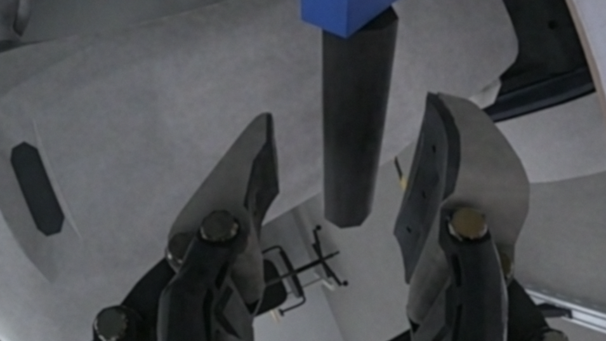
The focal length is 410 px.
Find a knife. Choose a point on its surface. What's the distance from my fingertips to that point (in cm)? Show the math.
Where the fingertips would meet: pixel (343, 124), depth ≈ 13.0 cm
Knife: pixel (349, 162), depth ≈ 13.6 cm
Ahead = object depth − fingertip depth = 13.6 − 13.0 = 0.6 cm
Right of the fingertips ≈ 0.2 cm
Down from the fingertips ≈ 1.2 cm
Distance = √(ahead² + right² + down²) = √(0.6² + 0.2² + 1.2²) = 1.4 cm
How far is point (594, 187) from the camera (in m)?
0.944
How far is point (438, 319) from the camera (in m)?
0.072
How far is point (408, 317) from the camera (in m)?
0.104
